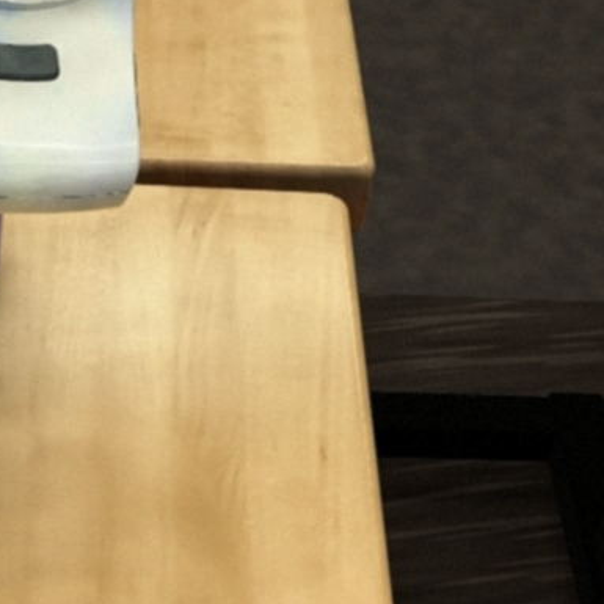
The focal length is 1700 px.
Need depth of point (327, 427) from the camera. Tell me briefly.
The depth is 67.6 centimetres.

From where this photo was taken, how far away is point (209, 392)? Tell me briefly.
It's roughly 68.3 centimetres from the lens.

What's the depth to point (323, 223)? Tell me briefly.
The depth is 76.5 centimetres.

How far is point (8, 457) from me, looking through this camera? Tell me briefly.
Depth: 64.7 centimetres.

